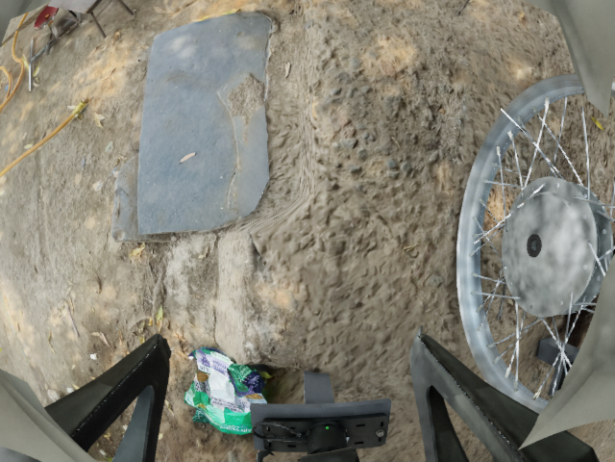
Distance from the jaw tips to point (587, 291) along the approach axis? Give it in centimeters.
Answer: Roughly 11 cm
Do we move right or left to line up with point (587, 291)?
Answer: Right
To get my fingers lined up with point (307, 418), which way and how far do I move sideways? Give it in centimeters.
Answer: Right 1 cm
